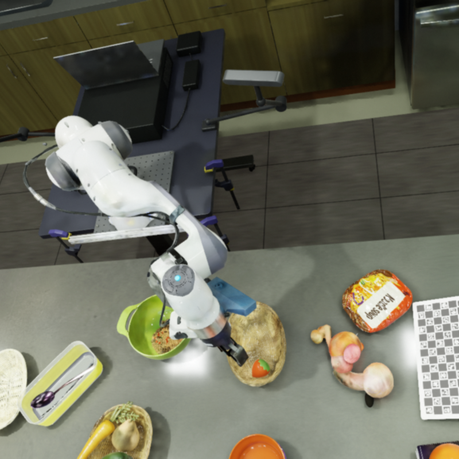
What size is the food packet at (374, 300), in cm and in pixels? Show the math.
Real size ~ 16.8 cm
Edges: (351, 318), (401, 281)
Size in pixels = sqrt((401 - 351)**2 + (318 - 281)**2) = 62 px
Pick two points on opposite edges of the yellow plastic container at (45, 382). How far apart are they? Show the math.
Real size ~ 12.7 cm
Edges: (43, 370), (75, 401)
Size in pixels = sqrt((75 - 43)**2 + (401 - 370)**2) = 45 px
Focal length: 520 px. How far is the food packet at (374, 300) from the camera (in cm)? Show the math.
Depth = focal length * real size / size in pixels = 520 * 16.8 / 62 = 140.9 cm
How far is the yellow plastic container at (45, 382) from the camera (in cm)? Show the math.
Depth = focal length * real size / size in pixels = 520 * 12.7 / 45 = 146.8 cm
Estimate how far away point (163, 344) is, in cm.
146.7
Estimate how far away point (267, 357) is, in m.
1.384
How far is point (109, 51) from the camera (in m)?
1.987
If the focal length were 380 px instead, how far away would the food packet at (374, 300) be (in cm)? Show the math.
Depth = focal length * real size / size in pixels = 380 * 16.8 / 62 = 103.0 cm
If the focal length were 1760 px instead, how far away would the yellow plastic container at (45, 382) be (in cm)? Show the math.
Depth = focal length * real size / size in pixels = 1760 * 12.7 / 45 = 496.7 cm
